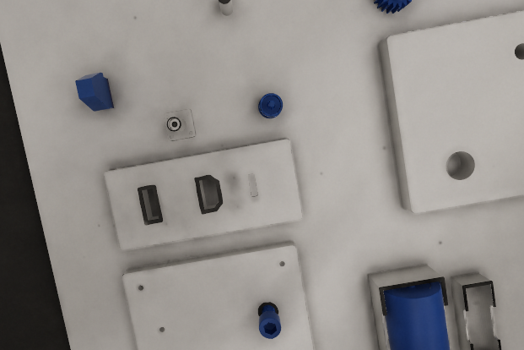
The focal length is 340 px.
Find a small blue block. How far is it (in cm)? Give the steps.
Position in the image: (92, 95)
Edges: (90, 74), (98, 110)
Span in pixels = √((98 - 90)² + (110 - 74)²) = 37 px
Actual span ≈ 2.1 cm
Distance from the camera = focal length · actual span / span in pixels = 340 · 2.1 / 37 = 19.3 cm
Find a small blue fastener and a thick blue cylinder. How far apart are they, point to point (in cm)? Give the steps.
Small blue fastener: at (272, 325), depth ≈ 19.9 cm
Thick blue cylinder: at (417, 316), depth ≈ 18.8 cm
Difference across the image ≈ 8.1 cm
Depth difference = 19.9 - 18.8 = 1.1 cm
Distance = √(difference across the image² + depth difference²) = √(8.1² + 1.1²) = 8.2 cm
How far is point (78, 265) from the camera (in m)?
0.222
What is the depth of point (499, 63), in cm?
19.5
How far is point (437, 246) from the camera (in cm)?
21.8
